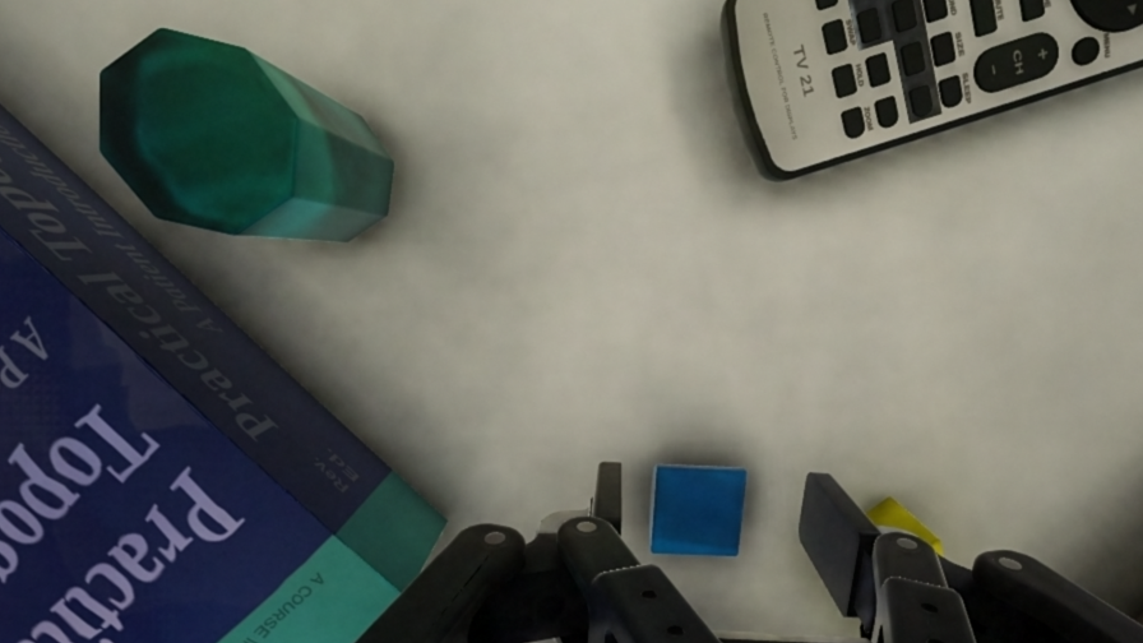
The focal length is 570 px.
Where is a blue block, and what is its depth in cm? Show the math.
Location: (686, 509)
Opposite edges: (650, 508), (742, 512)
Apparent size = √((742 - 650)² + (512 - 508)²) = 92 px
Actual size ≈ 2.9 cm
Depth = focal length × actual size / apparent size = 570 × 2.9 / 92 = 18.0 cm
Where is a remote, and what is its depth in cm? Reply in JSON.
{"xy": [1012, 7], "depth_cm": 14.3}
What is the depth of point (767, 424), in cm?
18.7
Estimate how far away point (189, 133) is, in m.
0.113
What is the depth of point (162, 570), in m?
0.143
